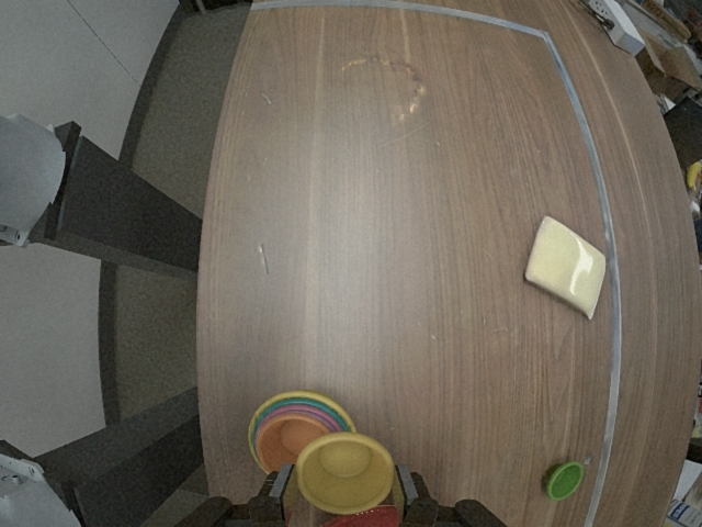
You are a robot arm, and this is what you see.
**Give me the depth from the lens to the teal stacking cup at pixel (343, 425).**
21.3 cm.

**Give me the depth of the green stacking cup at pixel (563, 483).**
24.3 cm.

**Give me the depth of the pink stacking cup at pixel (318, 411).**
21.1 cm.

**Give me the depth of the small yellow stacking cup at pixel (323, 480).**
16.3 cm.

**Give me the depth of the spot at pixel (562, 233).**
27.9 cm.

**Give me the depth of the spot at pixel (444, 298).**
28.4 cm.

